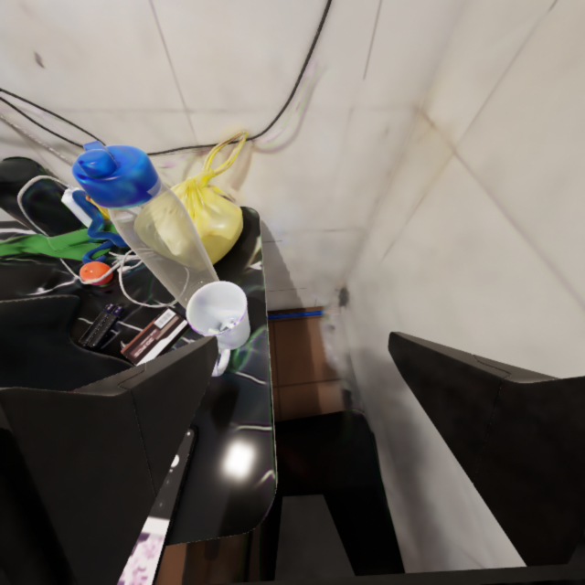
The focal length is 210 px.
measured depth of the plastic water bottle at (173, 232) - 24 cm
far object the small brown box at (162, 330) vs the white power strip at (69, 194) - the white power strip
nearer of the point at (437, 111) and the green cloth strap at (73, 240) - the point at (437, 111)
depth of the yellow plastic bag at (196, 195) - 39 cm
camera range gap the point at (281, 459) over the white mug at (223, 307) - 43 cm
the point at (18, 270) vs the point at (553, 69) depth delta - 22 cm
distance camera to the point at (368, 15) - 30 cm
